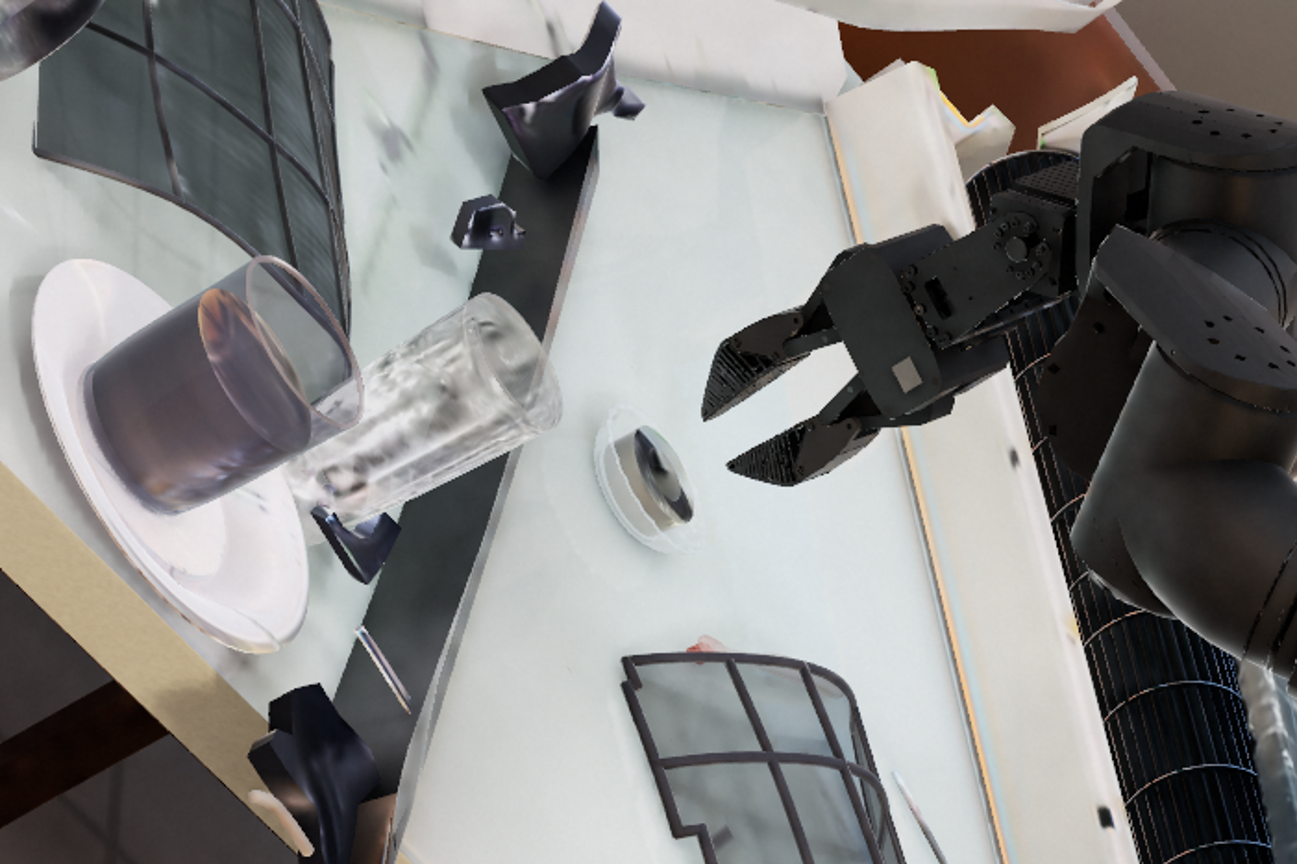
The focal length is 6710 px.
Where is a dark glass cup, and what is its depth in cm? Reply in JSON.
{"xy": [265, 393], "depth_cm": 281.3}
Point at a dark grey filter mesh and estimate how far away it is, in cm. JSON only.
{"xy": [766, 816], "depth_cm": 322.4}
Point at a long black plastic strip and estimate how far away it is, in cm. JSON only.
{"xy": [367, 763], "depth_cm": 284.0}
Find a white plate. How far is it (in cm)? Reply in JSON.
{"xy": [259, 544], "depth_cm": 292.4}
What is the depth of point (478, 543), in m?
3.030
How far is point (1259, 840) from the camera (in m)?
3.591
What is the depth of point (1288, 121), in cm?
312.1
